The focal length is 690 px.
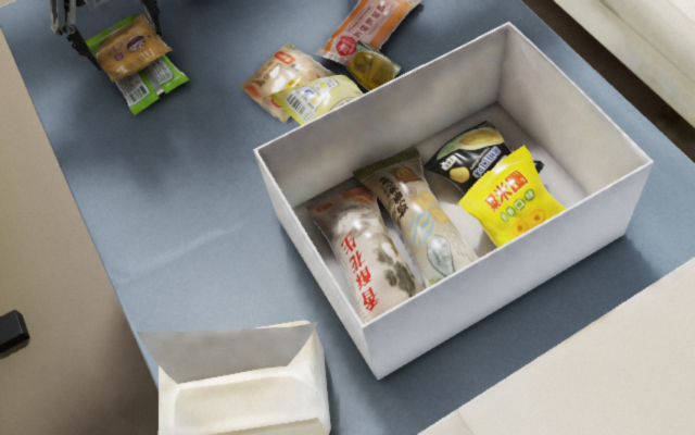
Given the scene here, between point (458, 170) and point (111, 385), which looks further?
point (111, 385)

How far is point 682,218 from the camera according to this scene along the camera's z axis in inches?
27.42

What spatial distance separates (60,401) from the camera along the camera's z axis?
1.268 meters

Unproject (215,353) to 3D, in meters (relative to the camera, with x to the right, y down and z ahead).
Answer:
(-0.107, 0.111, 0.558)

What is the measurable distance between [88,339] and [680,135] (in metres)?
1.267

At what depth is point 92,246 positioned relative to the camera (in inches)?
56.29

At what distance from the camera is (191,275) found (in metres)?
0.717

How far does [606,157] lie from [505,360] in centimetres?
21.4

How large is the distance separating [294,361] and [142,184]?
0.320 m

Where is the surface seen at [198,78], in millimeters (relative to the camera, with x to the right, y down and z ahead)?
(-186, -173, 854)

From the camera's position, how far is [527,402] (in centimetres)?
49.8

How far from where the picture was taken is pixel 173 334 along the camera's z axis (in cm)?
52.7

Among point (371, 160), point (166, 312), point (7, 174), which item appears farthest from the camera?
point (7, 174)

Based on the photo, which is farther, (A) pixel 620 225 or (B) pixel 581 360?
(A) pixel 620 225

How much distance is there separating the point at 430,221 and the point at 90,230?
37.4cm

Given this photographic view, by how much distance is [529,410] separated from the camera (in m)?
0.495

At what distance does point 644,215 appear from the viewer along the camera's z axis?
702mm
